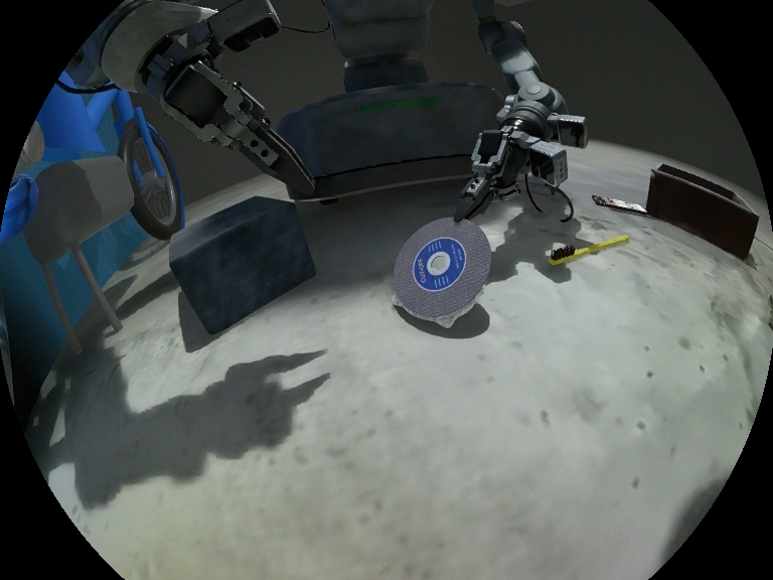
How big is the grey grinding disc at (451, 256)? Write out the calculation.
True size: about 10.4 cm
Edges: (403, 305), (480, 228)
Size in pixels = sqrt((480 - 403)^2 + (305 - 228)^2) = 109 px
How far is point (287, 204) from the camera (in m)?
0.307
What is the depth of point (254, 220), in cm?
28.3
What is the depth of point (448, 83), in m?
0.429
